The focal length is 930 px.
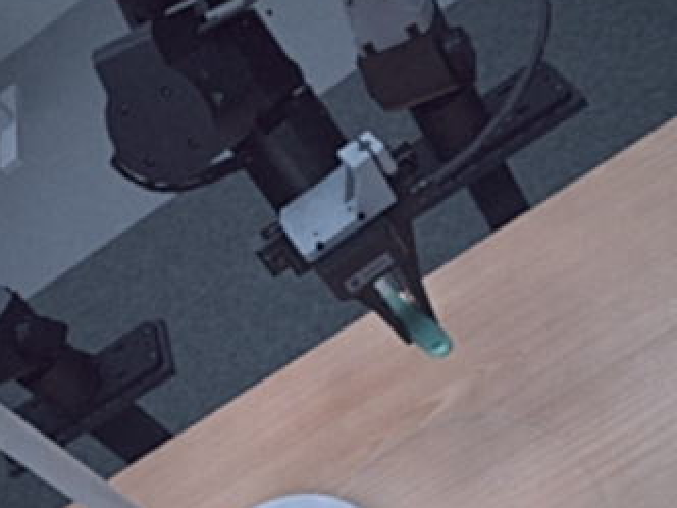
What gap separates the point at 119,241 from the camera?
237.1 centimetres

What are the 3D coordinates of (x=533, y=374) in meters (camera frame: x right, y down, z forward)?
(0.145, 0.090, 0.700)

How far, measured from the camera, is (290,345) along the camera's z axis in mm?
1789

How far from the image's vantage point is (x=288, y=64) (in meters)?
0.51

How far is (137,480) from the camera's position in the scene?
837 millimetres

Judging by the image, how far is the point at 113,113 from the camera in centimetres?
44.0

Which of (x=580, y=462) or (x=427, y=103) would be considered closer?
(x=580, y=462)

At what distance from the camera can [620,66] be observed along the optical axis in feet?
6.03

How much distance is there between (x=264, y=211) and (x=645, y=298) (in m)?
1.49

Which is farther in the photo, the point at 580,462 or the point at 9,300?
the point at 9,300

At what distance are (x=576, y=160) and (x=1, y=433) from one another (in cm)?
142.0

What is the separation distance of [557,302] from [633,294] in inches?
2.24

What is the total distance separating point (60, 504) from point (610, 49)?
141.4 centimetres

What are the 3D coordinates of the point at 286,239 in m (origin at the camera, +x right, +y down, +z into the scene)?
(-0.028, -0.007, 0.503)

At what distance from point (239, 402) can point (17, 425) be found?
36.8 centimetres

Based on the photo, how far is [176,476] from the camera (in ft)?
2.68

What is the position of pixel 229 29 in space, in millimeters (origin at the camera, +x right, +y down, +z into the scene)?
(-57, -116, 491)

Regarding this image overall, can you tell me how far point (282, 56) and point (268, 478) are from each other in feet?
1.27

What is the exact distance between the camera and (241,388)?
1779 mm

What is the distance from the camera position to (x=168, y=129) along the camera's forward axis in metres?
0.43
